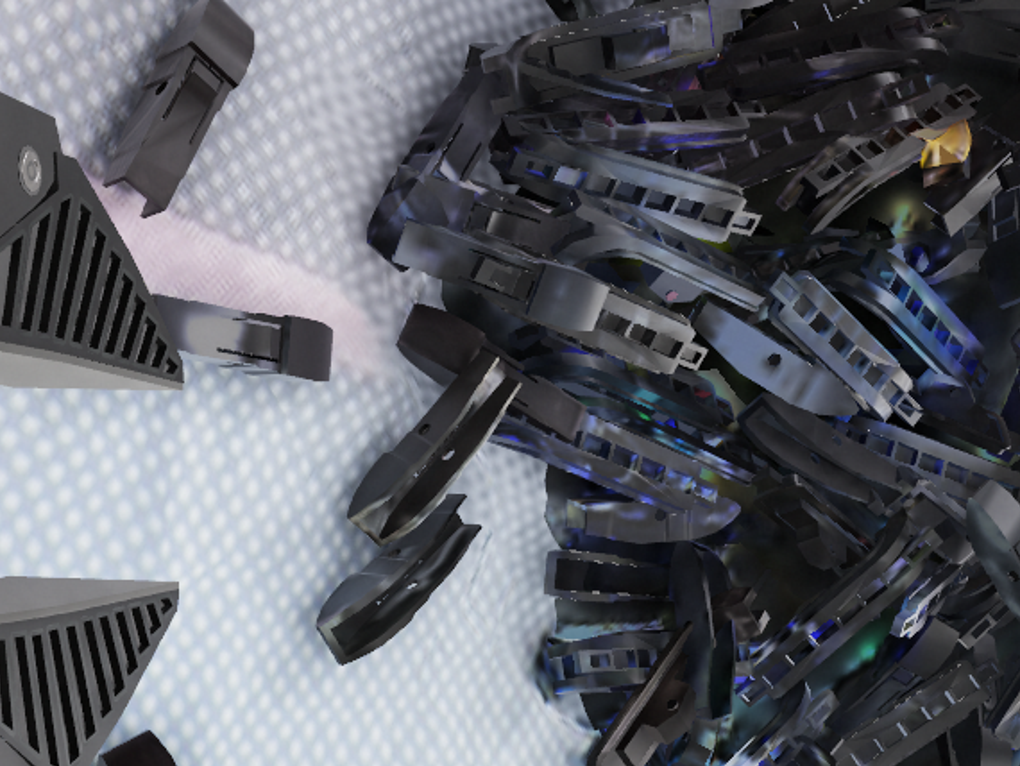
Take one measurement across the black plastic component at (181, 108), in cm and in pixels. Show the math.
Physical span: about 1.7 cm
Edges: (143, 85), (210, 125)
Span in the image = sqrt((210 - 143)^2 + (125 - 85)^2) = 78 px
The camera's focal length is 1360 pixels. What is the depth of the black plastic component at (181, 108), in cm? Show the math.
Depth = focal length * physical span / span in the image = 1360 * 1.7 / 78 = 29.6 cm
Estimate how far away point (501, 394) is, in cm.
33.8
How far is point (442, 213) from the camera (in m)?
0.329
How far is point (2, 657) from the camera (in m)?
0.156
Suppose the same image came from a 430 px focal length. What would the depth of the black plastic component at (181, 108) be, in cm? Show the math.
Depth = focal length * physical span / span in the image = 430 * 1.7 / 78 = 9.4 cm
